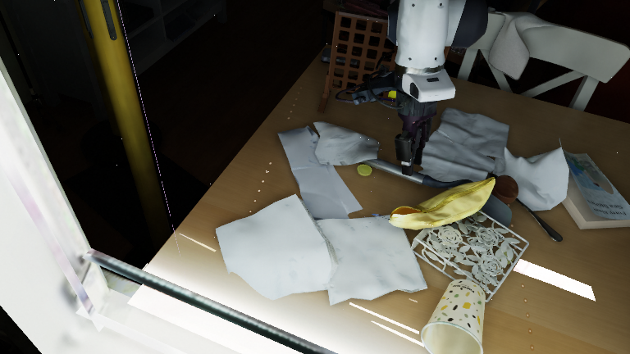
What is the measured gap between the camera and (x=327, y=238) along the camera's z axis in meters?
0.792

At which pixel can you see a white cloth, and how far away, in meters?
(504, 57), 1.196 meters

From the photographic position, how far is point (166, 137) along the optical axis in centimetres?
209.5

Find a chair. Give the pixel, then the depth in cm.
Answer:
(568, 42), 117.0 cm

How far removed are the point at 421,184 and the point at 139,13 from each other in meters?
1.895

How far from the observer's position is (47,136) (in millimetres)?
2033

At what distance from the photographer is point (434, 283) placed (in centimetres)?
75.8

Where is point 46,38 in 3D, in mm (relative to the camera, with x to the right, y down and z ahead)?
(-1179, -607, 1902)

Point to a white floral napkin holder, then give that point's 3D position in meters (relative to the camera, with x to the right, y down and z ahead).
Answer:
(452, 244), at (0.245, 0.121, 0.772)

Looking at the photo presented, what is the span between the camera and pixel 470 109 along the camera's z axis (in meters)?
1.152

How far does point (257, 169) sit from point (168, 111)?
1.496 m

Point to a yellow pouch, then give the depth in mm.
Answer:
(468, 194), 792 mm

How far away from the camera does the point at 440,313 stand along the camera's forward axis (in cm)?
64.5

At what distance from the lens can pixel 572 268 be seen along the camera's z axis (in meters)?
0.806

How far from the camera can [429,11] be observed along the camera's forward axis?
2.302ft

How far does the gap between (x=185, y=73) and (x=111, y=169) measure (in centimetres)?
83.2

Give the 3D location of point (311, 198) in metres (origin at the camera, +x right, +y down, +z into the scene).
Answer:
(-0.007, 0.044, 0.877)

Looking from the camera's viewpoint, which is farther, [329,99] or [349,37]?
[329,99]

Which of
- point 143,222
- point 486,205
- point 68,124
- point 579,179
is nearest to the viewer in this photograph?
point 486,205

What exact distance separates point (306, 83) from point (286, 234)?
541 mm

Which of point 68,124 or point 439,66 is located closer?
point 439,66

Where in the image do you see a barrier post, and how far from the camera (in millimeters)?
(116, 56), 944 millimeters
